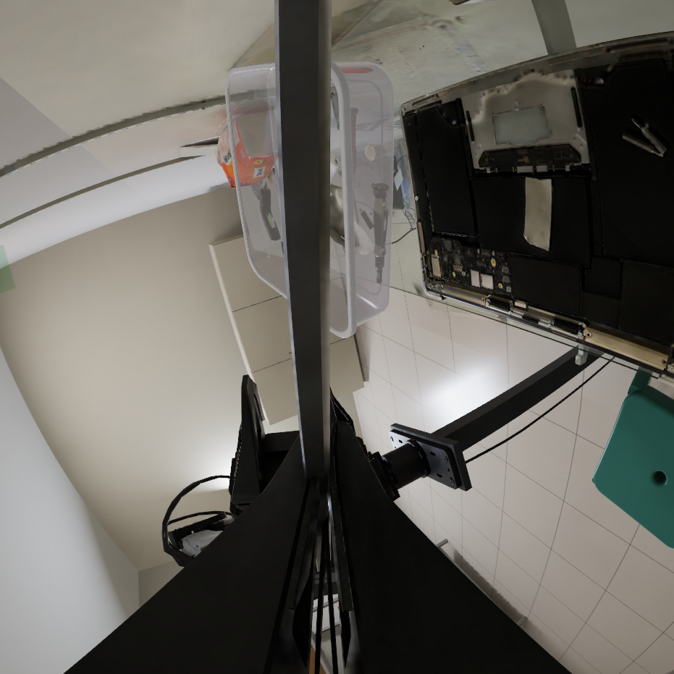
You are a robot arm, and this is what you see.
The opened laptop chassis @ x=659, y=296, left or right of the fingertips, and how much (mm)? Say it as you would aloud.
Right two hundred millimetres.
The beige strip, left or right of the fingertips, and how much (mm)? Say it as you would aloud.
Right one hundred fifty-six millimetres.
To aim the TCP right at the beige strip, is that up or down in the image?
Up.
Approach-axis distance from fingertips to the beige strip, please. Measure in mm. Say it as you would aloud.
One hundred eighty-four millimetres.
